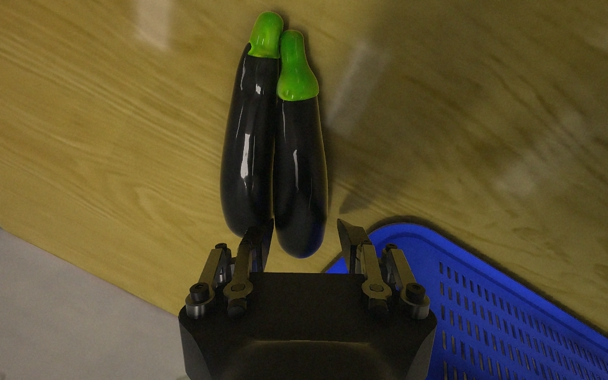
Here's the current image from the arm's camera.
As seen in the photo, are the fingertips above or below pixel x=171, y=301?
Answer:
above
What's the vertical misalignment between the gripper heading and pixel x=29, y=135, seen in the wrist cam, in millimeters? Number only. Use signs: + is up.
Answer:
+67
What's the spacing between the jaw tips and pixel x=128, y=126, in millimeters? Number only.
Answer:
176
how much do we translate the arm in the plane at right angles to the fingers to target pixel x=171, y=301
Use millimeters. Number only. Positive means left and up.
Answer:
(+189, -165)
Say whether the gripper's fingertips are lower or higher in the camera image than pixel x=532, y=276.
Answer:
higher
